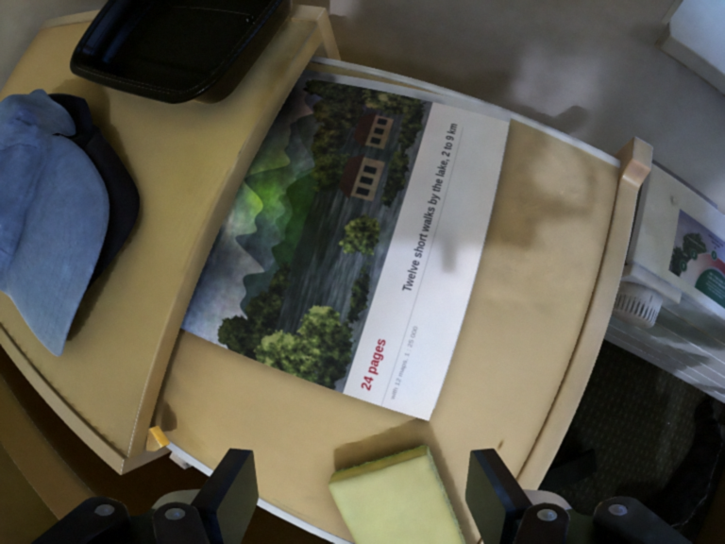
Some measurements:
* **the yellow sponge at x=398, y=491/the spot at x=85, y=110 closer to camera:** the yellow sponge at x=398, y=491
* **camera-to-spot at x=522, y=268 distance:** 23 centimeters
* **the spot at x=190, y=34 camera range:** 25 centimeters
